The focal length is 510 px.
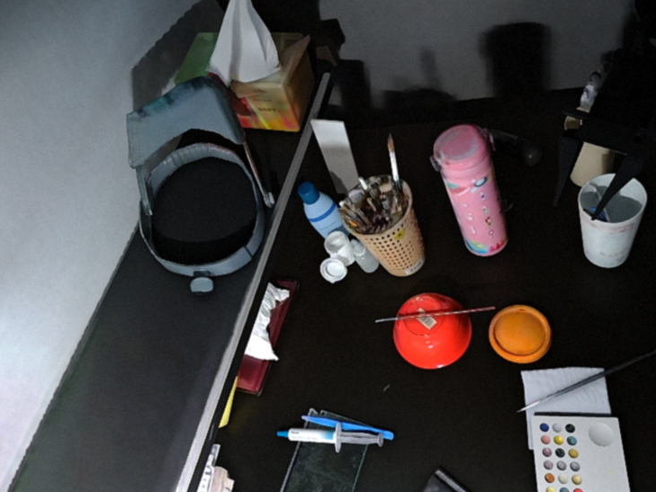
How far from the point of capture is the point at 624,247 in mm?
638

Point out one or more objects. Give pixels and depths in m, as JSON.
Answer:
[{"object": "blue plastic spatula", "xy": [375, 431], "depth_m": 0.688}, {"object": "red bowl", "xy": [431, 349], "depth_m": 0.683}, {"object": "head visor", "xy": [197, 111], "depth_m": 0.691}, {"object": "perforated basket", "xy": [398, 237], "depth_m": 0.702}]

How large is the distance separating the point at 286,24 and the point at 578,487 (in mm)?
873

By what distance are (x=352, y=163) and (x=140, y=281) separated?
386 mm

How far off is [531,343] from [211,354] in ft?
1.366

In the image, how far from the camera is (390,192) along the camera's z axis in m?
0.750

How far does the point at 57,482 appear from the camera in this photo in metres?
0.600

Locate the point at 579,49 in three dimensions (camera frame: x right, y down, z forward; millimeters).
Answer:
(423, -329, 857)

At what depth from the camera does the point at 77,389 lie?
0.656 m

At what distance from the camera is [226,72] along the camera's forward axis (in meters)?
0.720

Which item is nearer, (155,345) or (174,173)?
(155,345)

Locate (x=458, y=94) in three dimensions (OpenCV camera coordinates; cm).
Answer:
(25.9, -30.0, 101.0)

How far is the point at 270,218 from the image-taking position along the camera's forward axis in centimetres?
73.4

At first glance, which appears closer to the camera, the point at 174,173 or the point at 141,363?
the point at 141,363

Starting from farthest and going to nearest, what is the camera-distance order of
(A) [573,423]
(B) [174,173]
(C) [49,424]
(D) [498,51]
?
(D) [498,51], (B) [174,173], (C) [49,424], (A) [573,423]

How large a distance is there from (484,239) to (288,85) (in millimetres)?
358

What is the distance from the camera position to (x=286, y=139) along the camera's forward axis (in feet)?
2.621

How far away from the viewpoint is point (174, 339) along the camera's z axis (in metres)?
0.662
